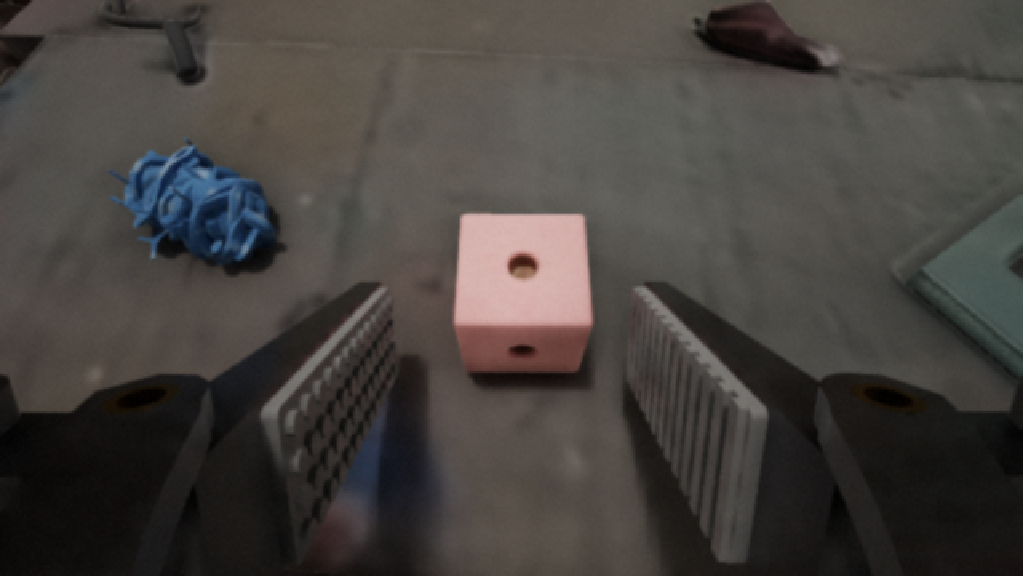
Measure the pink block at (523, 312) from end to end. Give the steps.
Actual size: about 4.0 cm
Endpoints: (523, 214), (523, 372)
Size in the image = 372 - 214 = 158 px
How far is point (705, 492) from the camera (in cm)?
6.7
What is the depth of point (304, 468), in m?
0.061
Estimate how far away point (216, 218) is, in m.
0.138
